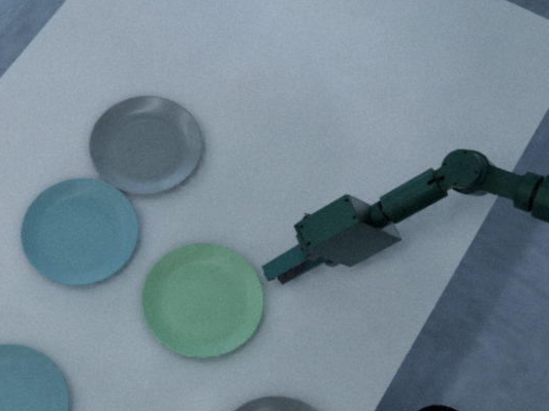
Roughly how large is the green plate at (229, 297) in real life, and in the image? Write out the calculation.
Real span ≈ 18.2 cm
Opposite edges: (141, 300), (263, 300)
Span in pixels = 263 - 141 = 122 px
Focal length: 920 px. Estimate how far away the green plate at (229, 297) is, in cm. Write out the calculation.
Depth = focal length × real span / span in pixels = 920 × 18.2 / 122 = 137.2 cm
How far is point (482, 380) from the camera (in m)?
2.091
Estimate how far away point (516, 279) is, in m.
2.185
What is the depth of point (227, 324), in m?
1.364
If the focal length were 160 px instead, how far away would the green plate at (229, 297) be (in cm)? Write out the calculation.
Depth = focal length × real span / span in pixels = 160 × 18.2 / 122 = 23.9 cm
